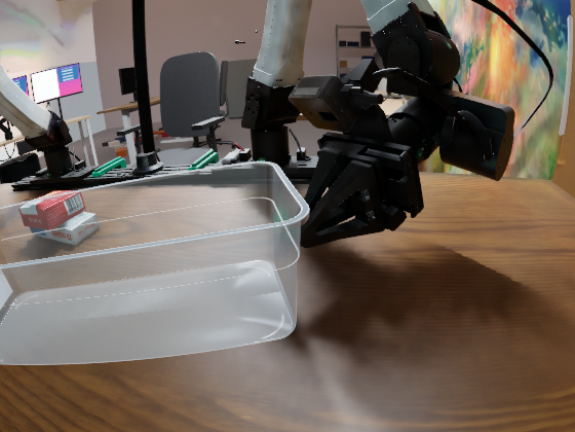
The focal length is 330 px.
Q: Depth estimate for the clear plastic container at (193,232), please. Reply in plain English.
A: The depth is 29.9 centimetres.
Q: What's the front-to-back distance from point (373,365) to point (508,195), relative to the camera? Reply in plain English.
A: The gap is 24.6 centimetres.
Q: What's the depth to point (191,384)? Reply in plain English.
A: Point (191,384) sits about 19.3 centimetres away.
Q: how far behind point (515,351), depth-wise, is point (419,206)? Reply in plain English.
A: Around 7.1 centimetres deeper.
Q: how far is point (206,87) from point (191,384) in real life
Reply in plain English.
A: Around 199.1 centimetres, point to point.
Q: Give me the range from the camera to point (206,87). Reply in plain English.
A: It's roughly 190.4 centimetres from the lens.
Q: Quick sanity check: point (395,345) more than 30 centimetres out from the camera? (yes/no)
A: No
